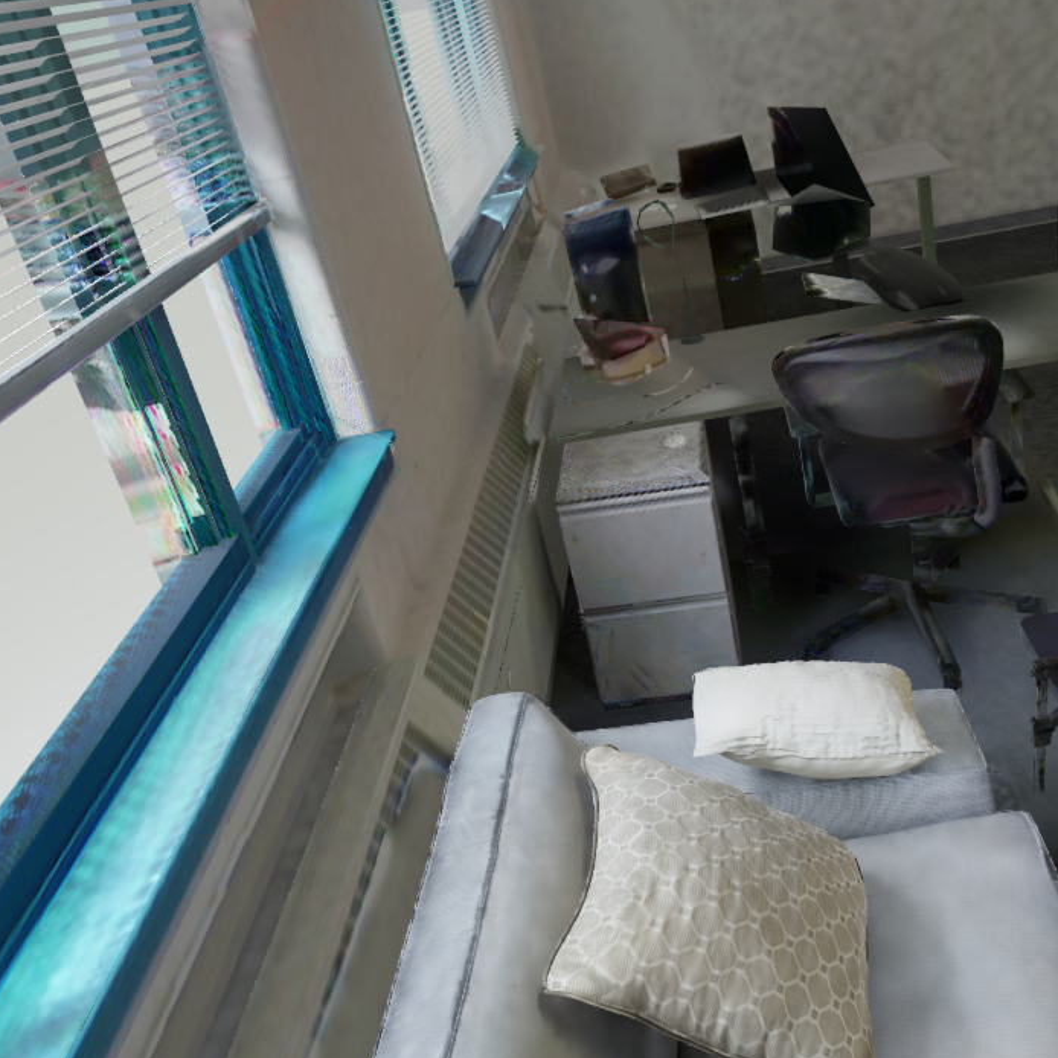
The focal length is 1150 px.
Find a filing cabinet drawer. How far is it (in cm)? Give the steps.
Pixel: (605, 538)
Endpoints: (572, 563), (720, 537)
Size in pixels = √((720 - 572)² + (563 - 537)²) = 150 px
True size ≈ 37.8 cm
Distance = focal length · true size / size in pixels = 1150 · 37.8 / 150 = 289.8 cm
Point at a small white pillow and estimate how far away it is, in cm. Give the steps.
Pixel: (790, 714)
Endpoints: (695, 719), (915, 719)
Size in pixels = 915 - 695 = 220 px
True size ≈ 37.9 cm
Distance = focal length · true size / size in pixels = 1150 · 37.9 / 220 = 198.1 cm
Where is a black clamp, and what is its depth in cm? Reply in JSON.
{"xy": [1048, 724], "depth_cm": 178.0}
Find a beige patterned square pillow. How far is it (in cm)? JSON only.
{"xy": [732, 891], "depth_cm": 153.7}
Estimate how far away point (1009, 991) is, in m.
1.66
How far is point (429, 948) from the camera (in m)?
1.42
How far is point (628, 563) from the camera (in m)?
2.88
